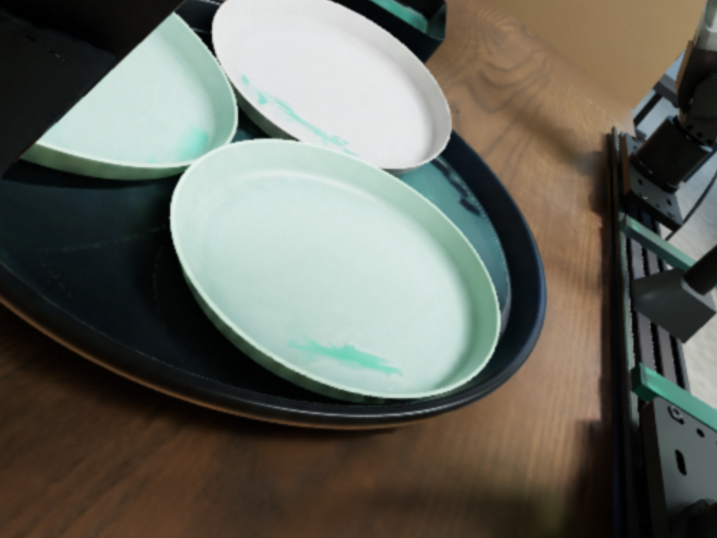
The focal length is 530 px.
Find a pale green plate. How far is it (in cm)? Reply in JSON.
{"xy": [293, 253], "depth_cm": 29.0}
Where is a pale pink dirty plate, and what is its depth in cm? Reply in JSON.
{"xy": [393, 116], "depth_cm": 43.3}
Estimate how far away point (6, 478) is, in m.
0.169
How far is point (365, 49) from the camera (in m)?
0.464
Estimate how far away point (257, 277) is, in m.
0.266
